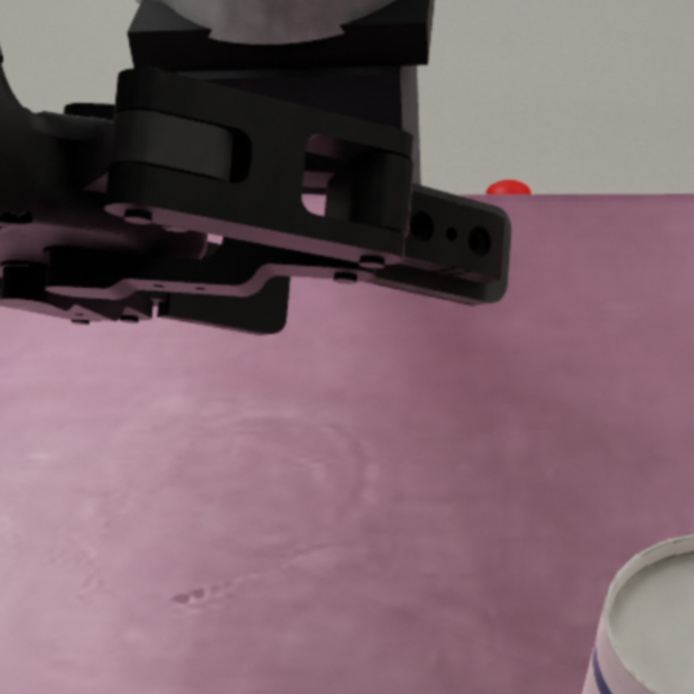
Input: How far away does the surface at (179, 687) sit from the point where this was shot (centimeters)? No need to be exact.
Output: 42cm.
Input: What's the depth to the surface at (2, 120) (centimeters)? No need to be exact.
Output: 25cm.
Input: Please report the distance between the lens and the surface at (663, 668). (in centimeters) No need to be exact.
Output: 29cm.
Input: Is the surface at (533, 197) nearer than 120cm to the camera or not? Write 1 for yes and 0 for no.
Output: 1
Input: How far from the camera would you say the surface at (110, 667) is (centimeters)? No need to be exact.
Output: 43cm.
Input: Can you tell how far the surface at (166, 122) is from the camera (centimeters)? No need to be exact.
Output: 23cm.
